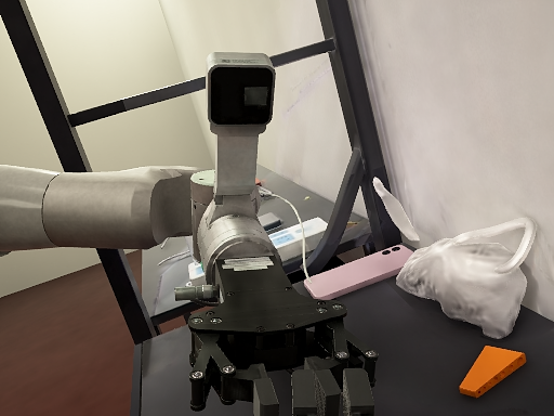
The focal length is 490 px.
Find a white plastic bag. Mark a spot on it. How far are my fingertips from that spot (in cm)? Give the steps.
Where the fingertips would meet: pixel (328, 390), depth ~ 17.3 cm
White plastic bag: pixel (488, 288), depth ~ 45.9 cm
Ahead = object depth - fingertip depth = 45.9 - 17.3 = 28.6 cm
Right of the fingertips ~ 18.1 cm
Down from the fingertips ~ 1.1 cm
Total distance = sqrt(ahead**2 + right**2 + down**2) = sqrt(28.6**2 + 18.1**2 + 1.1**2) = 33.9 cm
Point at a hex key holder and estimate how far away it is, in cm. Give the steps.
Pixel: (486, 375)
Edge pixels: (479, 355), (498, 382)
Apparent span = sqrt((498 - 479)**2 + (382 - 355)**2) = 33 px
Real span ~ 2.8 cm
Distance from the camera = focal length * real span / apparent span = 490 * 2.8 / 33 = 41.6 cm
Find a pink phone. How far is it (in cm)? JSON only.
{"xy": [337, 285], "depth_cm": 62.8}
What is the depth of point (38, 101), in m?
0.570
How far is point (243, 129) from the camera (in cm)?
32.9
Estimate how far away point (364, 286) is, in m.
0.620
